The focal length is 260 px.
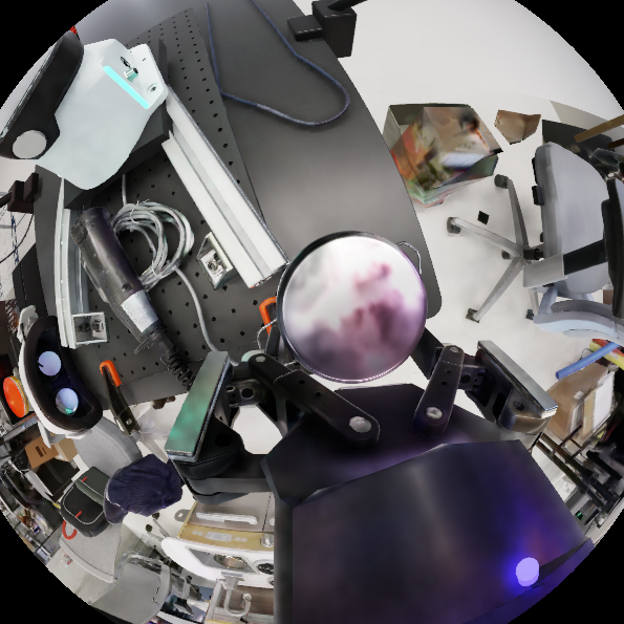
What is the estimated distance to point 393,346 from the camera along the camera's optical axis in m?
0.13

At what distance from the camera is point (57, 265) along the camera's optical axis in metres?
0.22

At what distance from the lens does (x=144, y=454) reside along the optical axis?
114.5cm

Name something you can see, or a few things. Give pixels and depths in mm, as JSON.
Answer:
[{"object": "headset", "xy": [64, 393], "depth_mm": 254}, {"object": "chair", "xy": [574, 220], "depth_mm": 420}, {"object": "grey cable", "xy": [181, 222], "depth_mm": 218}, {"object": "backpack", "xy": [91, 493], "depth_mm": 541}, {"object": "navy jacket", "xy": [154, 489], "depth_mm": 536}, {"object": "black cylinder", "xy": [112, 276], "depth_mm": 207}]

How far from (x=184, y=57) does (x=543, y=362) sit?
1.77m

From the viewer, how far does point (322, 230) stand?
0.25m

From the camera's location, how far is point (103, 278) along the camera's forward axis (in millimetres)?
207

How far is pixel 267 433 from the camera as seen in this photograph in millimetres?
1065

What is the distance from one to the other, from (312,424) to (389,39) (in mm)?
1630

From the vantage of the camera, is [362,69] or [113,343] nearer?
[113,343]

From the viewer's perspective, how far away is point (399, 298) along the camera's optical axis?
131 mm

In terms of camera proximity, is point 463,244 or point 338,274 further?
point 463,244

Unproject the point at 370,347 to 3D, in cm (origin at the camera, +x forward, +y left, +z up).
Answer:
(13.3, -3.1, -1.9)

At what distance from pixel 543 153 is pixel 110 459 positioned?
178.6cm

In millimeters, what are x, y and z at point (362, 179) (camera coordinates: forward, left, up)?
(242, -53, 140)

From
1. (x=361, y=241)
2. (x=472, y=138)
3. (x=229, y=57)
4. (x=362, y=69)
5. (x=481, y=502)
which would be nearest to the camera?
(x=481, y=502)

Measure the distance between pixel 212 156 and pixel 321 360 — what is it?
0.674ft

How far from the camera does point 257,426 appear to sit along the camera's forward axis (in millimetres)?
1061
